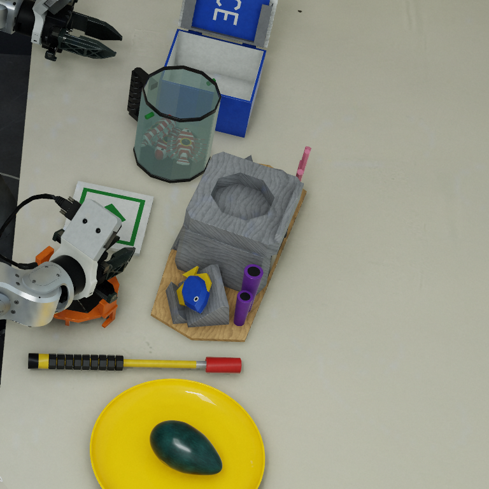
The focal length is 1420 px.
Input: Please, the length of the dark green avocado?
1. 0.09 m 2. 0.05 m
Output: 1. 0.09 m
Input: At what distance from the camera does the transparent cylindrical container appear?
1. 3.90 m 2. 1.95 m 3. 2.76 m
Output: 2. 1.95 m
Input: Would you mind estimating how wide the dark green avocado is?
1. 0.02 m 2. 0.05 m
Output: 2. 0.05 m
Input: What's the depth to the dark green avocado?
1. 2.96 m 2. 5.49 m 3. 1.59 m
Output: 3. 1.59 m
